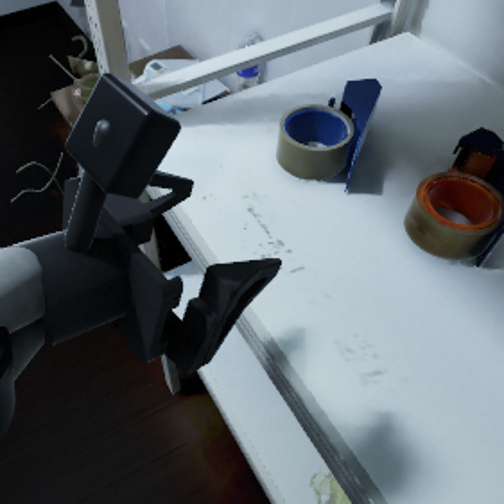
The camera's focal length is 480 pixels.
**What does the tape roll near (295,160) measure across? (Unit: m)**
0.085 meters

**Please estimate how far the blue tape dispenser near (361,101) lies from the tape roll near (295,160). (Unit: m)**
0.111 meters

